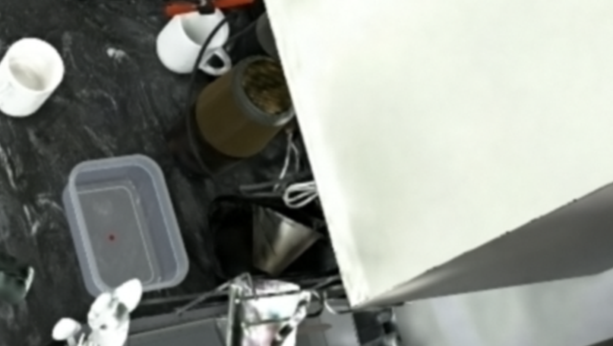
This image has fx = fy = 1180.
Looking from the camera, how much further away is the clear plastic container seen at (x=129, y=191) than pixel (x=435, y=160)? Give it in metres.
0.56 meters
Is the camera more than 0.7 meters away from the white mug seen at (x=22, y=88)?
yes
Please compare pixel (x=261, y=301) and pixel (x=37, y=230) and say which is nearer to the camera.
pixel (x=261, y=301)
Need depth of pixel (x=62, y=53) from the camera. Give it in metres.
1.61 meters
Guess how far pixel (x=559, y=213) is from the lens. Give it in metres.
0.93 meters
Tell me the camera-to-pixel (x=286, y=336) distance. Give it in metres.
1.24 meters
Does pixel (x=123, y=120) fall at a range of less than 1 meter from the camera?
no
